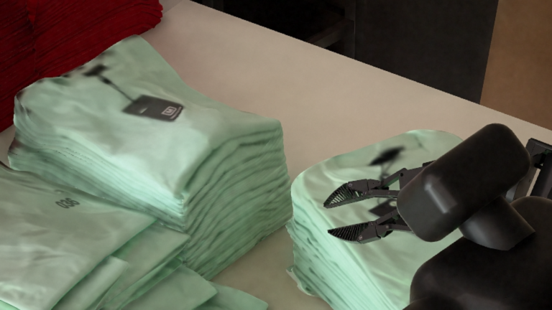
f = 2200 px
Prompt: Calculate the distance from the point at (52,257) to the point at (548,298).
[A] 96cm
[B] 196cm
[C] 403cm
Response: [A] 96cm

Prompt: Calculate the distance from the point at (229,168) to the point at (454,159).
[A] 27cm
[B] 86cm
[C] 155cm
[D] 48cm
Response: [B] 86cm

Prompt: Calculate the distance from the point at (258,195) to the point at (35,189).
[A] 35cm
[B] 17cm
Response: [A] 35cm

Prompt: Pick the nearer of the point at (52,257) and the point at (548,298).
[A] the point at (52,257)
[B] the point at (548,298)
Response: [B] the point at (548,298)

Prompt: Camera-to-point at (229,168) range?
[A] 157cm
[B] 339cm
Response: [B] 339cm

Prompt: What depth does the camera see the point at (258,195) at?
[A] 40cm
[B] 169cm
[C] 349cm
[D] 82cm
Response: [C] 349cm

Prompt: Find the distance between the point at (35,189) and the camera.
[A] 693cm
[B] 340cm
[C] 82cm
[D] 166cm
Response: [B] 340cm

